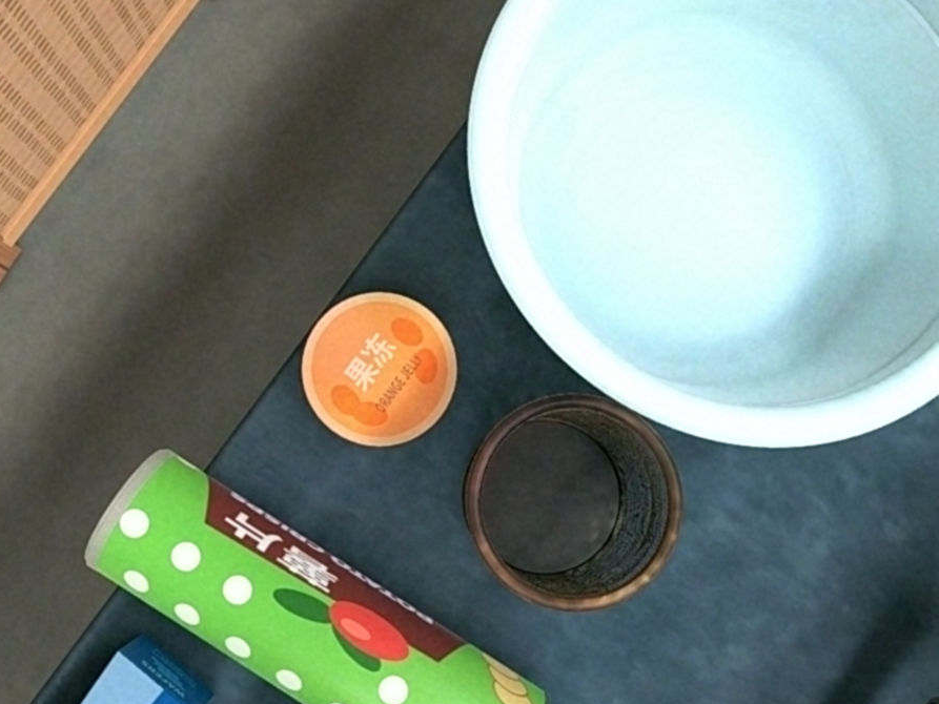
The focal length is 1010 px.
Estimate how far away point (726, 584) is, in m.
0.545
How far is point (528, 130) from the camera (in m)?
0.531
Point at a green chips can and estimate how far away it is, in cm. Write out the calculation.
Pixel: (378, 648)
Opposite edges: (290, 695), (366, 576)
Span in pixels = √((366 - 290)² + (695 - 576)²) = 141 px
Real span ≈ 6.6 cm
Distance = focal length · real span / span in pixels = 1010 · 6.6 / 141 = 47.3 cm
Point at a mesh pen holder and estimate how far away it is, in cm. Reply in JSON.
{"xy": [559, 485], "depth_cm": 54.4}
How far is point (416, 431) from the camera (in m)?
0.501
